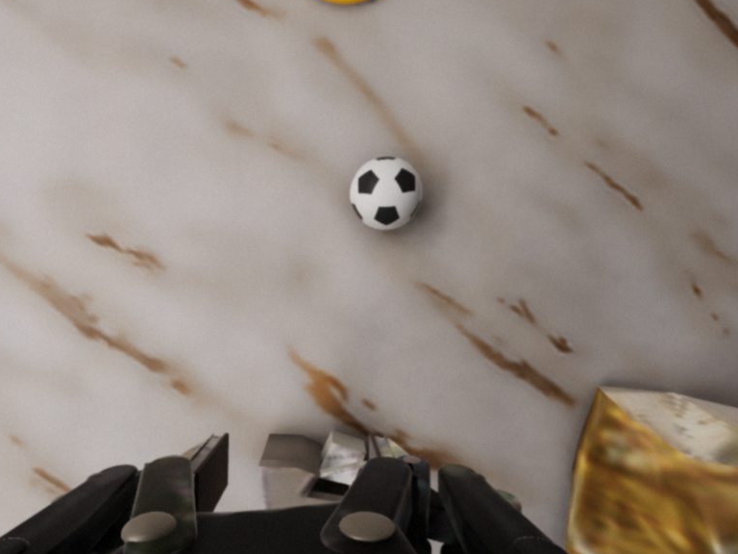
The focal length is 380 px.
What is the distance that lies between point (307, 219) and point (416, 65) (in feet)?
0.319

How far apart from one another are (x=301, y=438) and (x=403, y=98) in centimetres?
18.7

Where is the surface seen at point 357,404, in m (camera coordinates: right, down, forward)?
(-0.008, 0.070, 0.205)

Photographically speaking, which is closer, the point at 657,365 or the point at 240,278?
the point at 240,278

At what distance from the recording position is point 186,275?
7.51 inches

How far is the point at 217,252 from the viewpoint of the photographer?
0.631 feet

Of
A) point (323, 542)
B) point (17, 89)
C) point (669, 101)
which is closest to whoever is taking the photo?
point (323, 542)

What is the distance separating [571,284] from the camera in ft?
0.707

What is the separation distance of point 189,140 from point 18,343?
0.144m

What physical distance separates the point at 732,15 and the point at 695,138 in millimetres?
63

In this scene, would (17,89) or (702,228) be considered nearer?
(17,89)

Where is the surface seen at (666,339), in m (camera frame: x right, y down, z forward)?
(0.156, 0.034, 0.223)

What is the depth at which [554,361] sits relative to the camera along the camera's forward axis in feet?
0.710

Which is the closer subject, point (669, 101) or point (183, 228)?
point (183, 228)

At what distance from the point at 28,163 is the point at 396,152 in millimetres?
195

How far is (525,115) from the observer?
20.9 cm

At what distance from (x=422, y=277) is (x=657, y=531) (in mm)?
151

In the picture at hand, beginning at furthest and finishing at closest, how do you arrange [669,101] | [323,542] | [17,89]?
[669,101], [17,89], [323,542]

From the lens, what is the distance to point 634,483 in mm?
191

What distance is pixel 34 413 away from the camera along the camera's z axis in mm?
184

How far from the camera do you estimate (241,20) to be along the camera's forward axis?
189 mm

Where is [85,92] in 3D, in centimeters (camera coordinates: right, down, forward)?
(-15.0, -9.6, 18.1)

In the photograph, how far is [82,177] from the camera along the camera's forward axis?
18.2 centimetres
